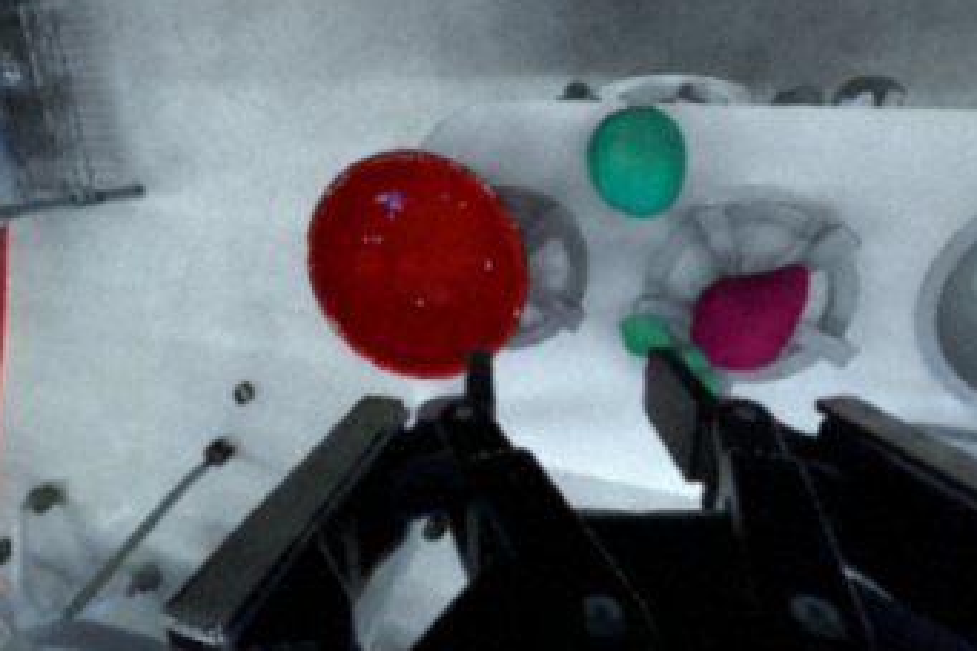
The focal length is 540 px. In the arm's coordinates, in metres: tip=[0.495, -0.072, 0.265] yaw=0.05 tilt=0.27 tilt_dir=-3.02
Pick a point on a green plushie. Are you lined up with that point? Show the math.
Green plushie: at (654, 153)
Spot straight below the gripper: (602, 219)
Offset right in the image ≈ 0.029 m
Offset up in the image ≈ 0.051 m
Image right, in the arm's axes = (cos(yaw), sin(yaw)) = (cos(0.05), sin(0.05)) = (0.999, 0.050)
Image up, in the arm's axes = (-sin(yaw), cos(yaw)) = (-0.050, 0.999)
Move = offset right · image right + offset up · image up = 0.029 · (0.999, 0.050) + 0.051 · (-0.050, 0.999) = (0.026, 0.052) m
Goal = tip + move = (0.495, -0.072) + (0.026, 0.052) = (0.521, -0.020) m
Distance to move = √(0.026² + 0.052²) = 0.058 m
Lined up (within 0.02 m)? 0.058 ≥ 0.02, so no
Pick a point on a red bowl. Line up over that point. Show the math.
Red bowl: at (456, 285)
Spot straight below the gripper: (602, 219)
Offset right in the image ≈ -0.103 m
Offset up in the image ≈ -0.050 m
Image right, in the arm's axes = (cos(yaw), sin(yaw)) = (cos(0.05), sin(0.05)) = (0.999, 0.050)
Image up, in the arm's axes = (-sin(yaw), cos(yaw)) = (-0.050, 0.999)
Move = offset right · image right + offset up · image up = -0.103 · (0.999, 0.050) + (-0.050) · (-0.050, 0.999) = (-0.100, -0.055) m
Goal = tip + move = (0.495, -0.072) + (-0.100, -0.055) = (0.395, -0.127) m
Distance to move = √((-0.100)² + (-0.055)²) = 0.114 m
Lined up to begin with (within 0.02 m)? 0.114 ≥ 0.02, so no
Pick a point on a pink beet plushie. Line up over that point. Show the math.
Pink beet plushie: at (740, 339)
Spot straight below the gripper: (602, 219)
Offset right in the image ≈ 0.085 m
Offset up in the image ≈ -0.056 m
Image right, in the arm's axes = (cos(yaw), sin(yaw)) = (cos(0.05), sin(0.05)) = (0.999, 0.050)
Image up, in the arm's axes = (-sin(yaw), cos(yaw)) = (-0.050, 0.999)
Move = offset right · image right + offset up · image up = 0.085 · (0.999, 0.050) + (-0.056) · (-0.050, 0.999) = (0.088, -0.052) m
Goal = tip + move = (0.495, -0.072) + (0.088, -0.052) = (0.583, -0.124) m
Distance to move = √(0.088² + (-0.052)²) = 0.102 m
Lined up to begin with (within 0.02 m)? 0.102 ≥ 0.02, so no
